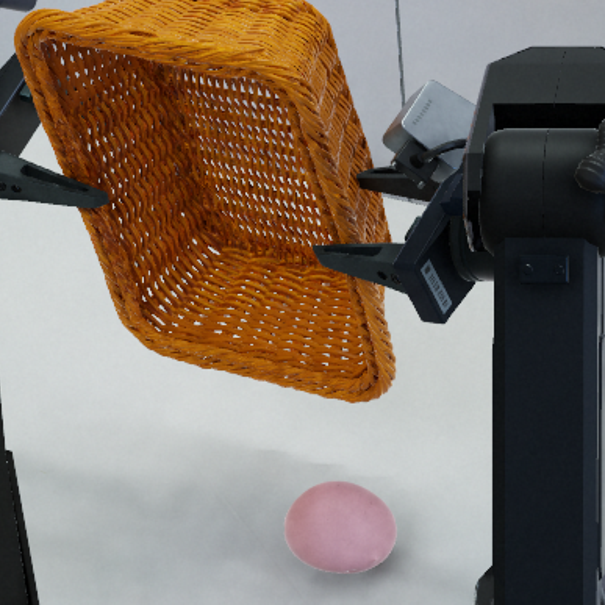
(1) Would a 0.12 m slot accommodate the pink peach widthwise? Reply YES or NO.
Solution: YES
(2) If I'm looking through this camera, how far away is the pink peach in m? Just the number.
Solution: 2.16
